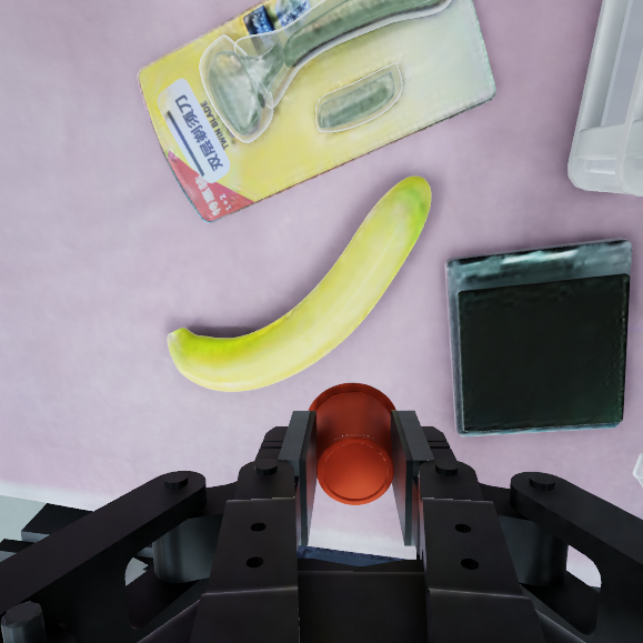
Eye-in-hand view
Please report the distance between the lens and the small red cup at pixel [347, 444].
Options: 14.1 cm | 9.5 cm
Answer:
14.1 cm
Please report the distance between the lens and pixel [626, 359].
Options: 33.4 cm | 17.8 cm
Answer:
33.4 cm
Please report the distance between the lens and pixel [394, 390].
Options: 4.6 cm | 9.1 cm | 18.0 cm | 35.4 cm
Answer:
35.4 cm
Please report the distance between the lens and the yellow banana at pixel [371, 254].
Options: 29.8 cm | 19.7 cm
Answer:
29.8 cm
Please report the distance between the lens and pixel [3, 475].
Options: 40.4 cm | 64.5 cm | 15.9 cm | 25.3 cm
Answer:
40.4 cm
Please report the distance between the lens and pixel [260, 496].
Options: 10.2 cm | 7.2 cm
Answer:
10.2 cm
